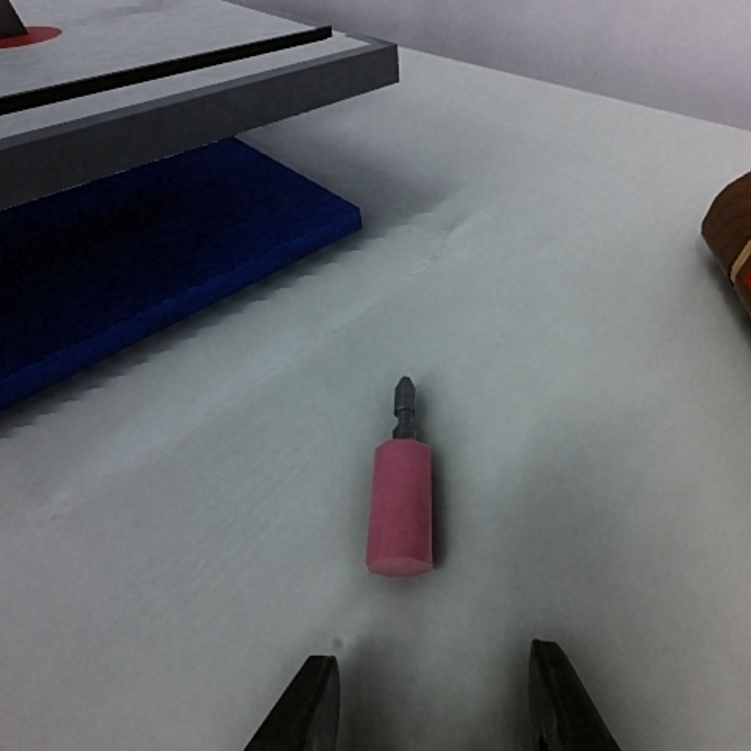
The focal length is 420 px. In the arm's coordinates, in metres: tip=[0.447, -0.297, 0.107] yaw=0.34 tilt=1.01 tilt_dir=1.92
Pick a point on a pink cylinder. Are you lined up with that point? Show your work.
Pink cylinder: at (401, 540)
Where the gripper would land, going straight down: (420, 683)
Error right in the image: about -0.005 m
Error up in the image: about 0.026 m
Image right, in the arm's axes = (cos(yaw), sin(yaw)) = (cos(0.34), sin(0.34)) = (0.943, 0.333)
Image up, in the arm's axes = (-sin(yaw), cos(yaw)) = (-0.333, 0.943)
Move = error right * image right + error up * image up = -0.005 * (0.943, 0.333) + 0.026 * (-0.333, 0.943) = (-0.013, 0.023) m
New position = tip + move = (0.447, -0.297) + (-0.013, 0.023) = (0.434, -0.274) m
Length of the move = sqrt((-0.013)^2 + 0.023^2) = 0.026 m
Lined up (within 0.02 m)? 0.026 >= 0.02, so no
